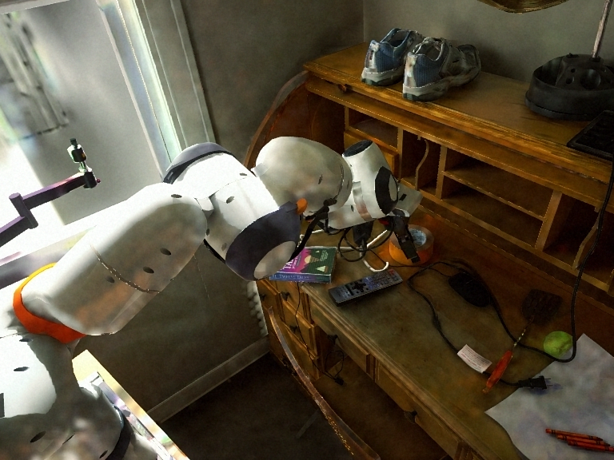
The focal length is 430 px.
How far into the scene is the surface at column 197, row 125, counting from the camera? A rough figure will do. Spell it out.
one hundred seventeen centimetres

distance camera the blue grey shoe at pixel column 436, row 76
A rough figure will do. Spell it out.
ninety-two centimetres

How far is it from the tennis ball at pixel column 558, row 347 over to the spatula at pixel column 502, row 364? A rough figure will do. Spell it out.
eleven centimetres

From the camera's point of view, which is nearer: the surface at column 258, row 24 or the tennis ball at pixel column 558, row 347?
the tennis ball at pixel column 558, row 347

How long would a straight line from the desk lamp at pixel column 564, row 89 to the blue grey shoe at pixel column 436, row 76 be? A rough figure will do. Spell it out.
twenty-four centimetres

Does the camera see the desk lamp at pixel column 564, row 89 from a shorter distance than the surface at column 222, row 17? Answer yes or no.
yes

Which of these is closer to the viewer: the surface at column 483, row 12 or the spatula at pixel column 502, row 364?
the spatula at pixel column 502, row 364

Give the depth of the surface at column 575, row 454 relative to the camera. A rough figure will do. Spell it out.
seventy-six centimetres

